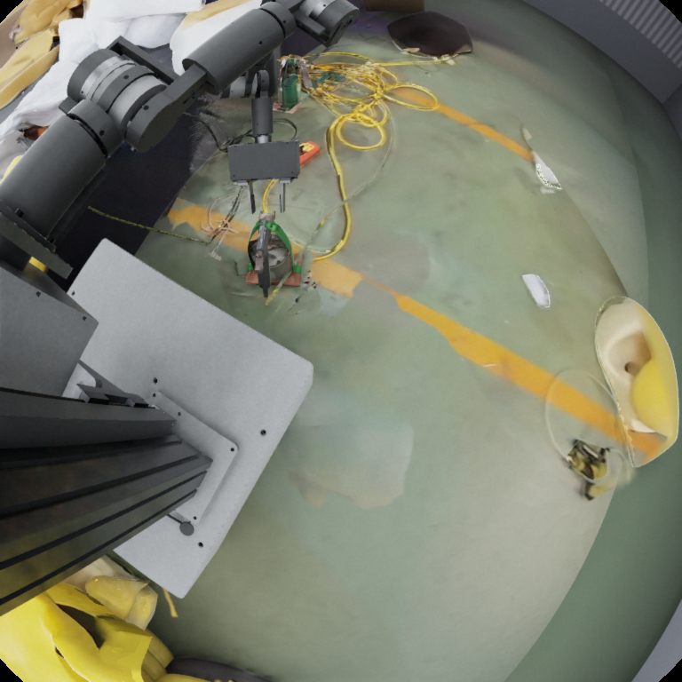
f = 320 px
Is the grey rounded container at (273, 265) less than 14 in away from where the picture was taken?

no

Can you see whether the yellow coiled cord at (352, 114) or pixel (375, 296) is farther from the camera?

yellow coiled cord at (352, 114)

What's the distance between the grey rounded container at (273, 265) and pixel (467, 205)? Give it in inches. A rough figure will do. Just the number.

30

